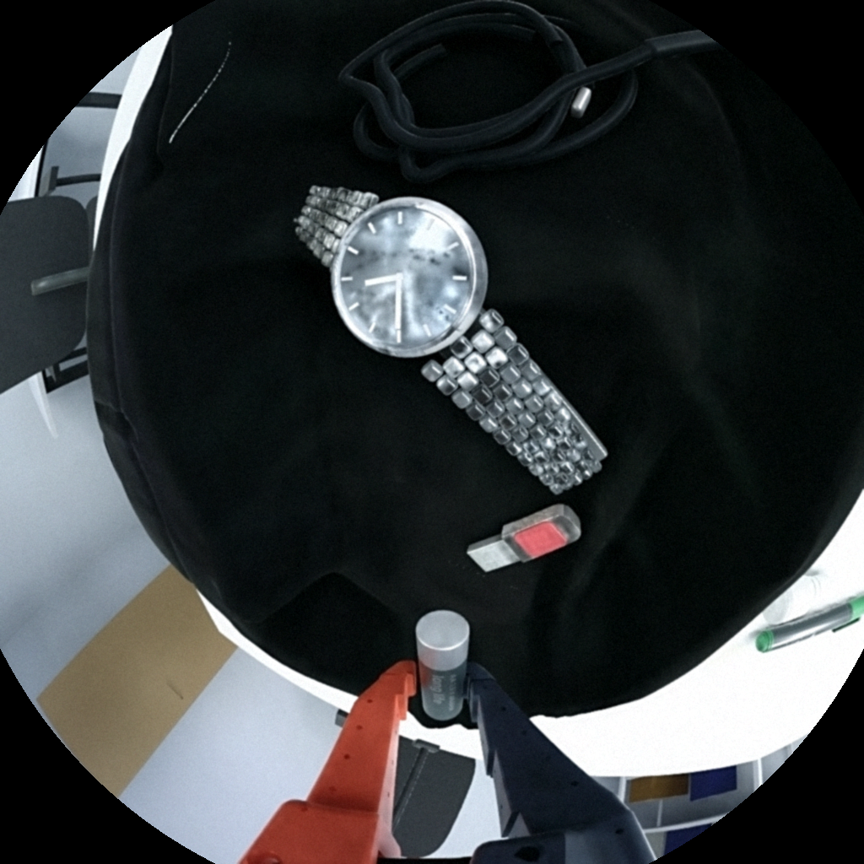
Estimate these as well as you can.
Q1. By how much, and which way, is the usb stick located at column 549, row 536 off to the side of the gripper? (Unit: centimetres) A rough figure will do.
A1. For the usb stick located at column 549, row 536: 4 cm to the right.

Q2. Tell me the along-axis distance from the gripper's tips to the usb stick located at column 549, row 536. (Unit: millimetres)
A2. The usb stick located at column 549, row 536: 12 mm.

